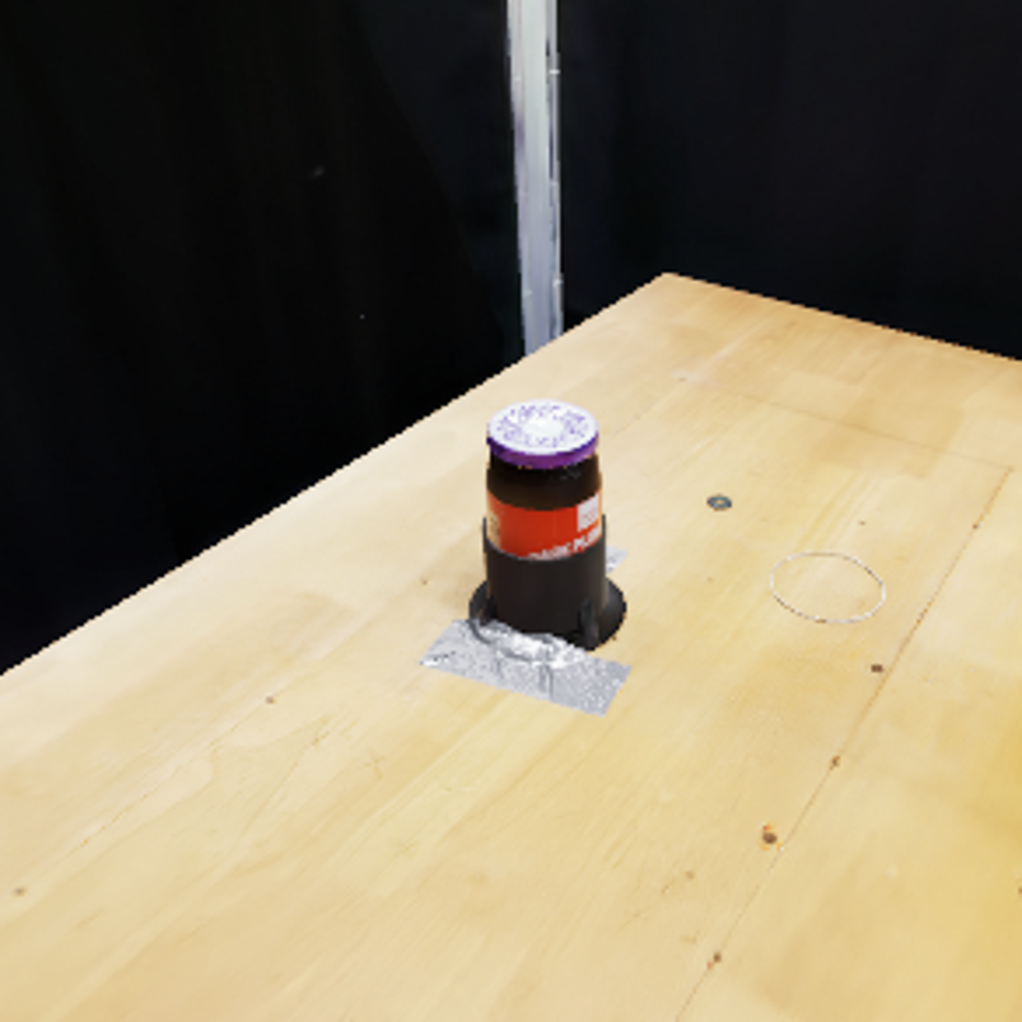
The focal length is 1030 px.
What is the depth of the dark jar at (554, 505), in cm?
61.4
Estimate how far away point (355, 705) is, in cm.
60.8
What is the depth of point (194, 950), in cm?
47.7
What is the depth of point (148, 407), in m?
0.976
